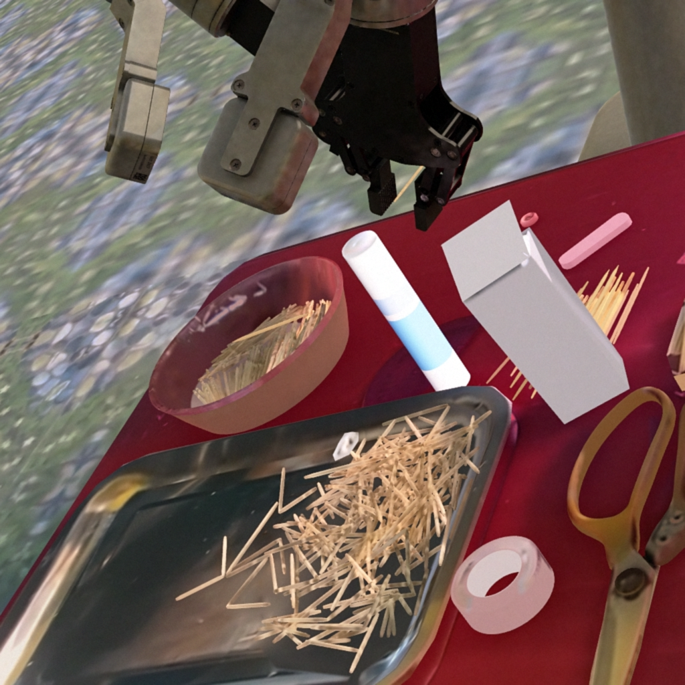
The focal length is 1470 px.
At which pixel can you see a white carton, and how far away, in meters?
(478, 260), 0.692 meters

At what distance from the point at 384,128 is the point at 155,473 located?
27.8 centimetres

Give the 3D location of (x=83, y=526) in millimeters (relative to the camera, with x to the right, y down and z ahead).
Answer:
(-160, 114, 909)

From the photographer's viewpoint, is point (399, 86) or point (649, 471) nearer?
point (649, 471)

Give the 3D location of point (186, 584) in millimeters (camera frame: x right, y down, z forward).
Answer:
(-85, 133, 807)

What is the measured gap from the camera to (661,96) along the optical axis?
1.162m

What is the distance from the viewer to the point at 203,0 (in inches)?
32.39

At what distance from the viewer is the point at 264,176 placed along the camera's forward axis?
653mm

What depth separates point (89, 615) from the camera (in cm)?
83.9

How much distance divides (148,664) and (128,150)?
268mm

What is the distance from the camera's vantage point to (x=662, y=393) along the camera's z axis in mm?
696

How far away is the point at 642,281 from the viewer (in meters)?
0.791

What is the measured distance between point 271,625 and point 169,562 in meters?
0.126

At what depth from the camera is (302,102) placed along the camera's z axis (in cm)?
65.2

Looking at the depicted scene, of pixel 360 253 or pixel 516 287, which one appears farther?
pixel 360 253

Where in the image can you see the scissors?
(631, 598)

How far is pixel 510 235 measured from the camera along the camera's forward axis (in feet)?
2.267

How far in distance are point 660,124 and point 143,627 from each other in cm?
60.9

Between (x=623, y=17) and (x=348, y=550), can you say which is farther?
(x=623, y=17)

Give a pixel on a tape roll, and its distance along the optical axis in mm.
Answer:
[477,568], 662 mm
